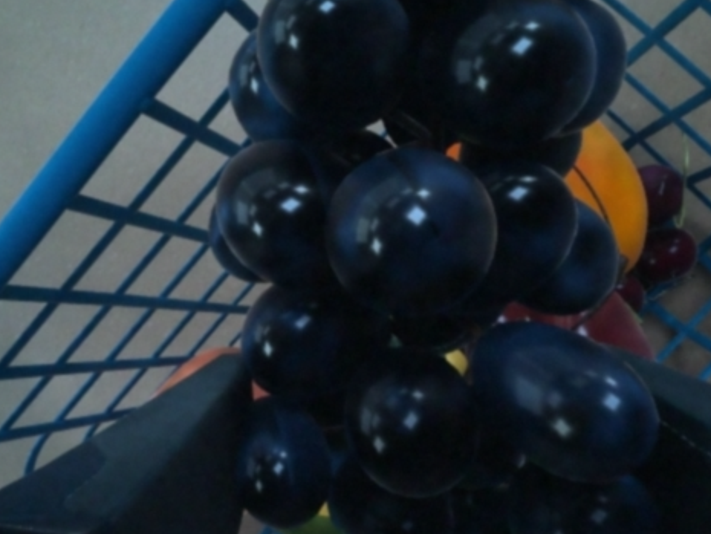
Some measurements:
Query: tcp to the cherry near x=672, y=259 along the approach axis, how far
Use a full sentence.
Result: The forward distance from the fingertips along the gripper's pointing direction to the cherry near x=672, y=259 is 18.0 centimetres.
Query: how far to the blue plastic basket near x=178, y=25 from the fingertips
Use a full sentence.
Result: The Euclidean distance from the gripper fingertips to the blue plastic basket near x=178, y=25 is 9.9 centimetres.
Query: You're trying to reach the cherry near x=672, y=259. Move left or right? Use a full sentence.
Result: To line up with the cherry near x=672, y=259, the gripper must shift right.
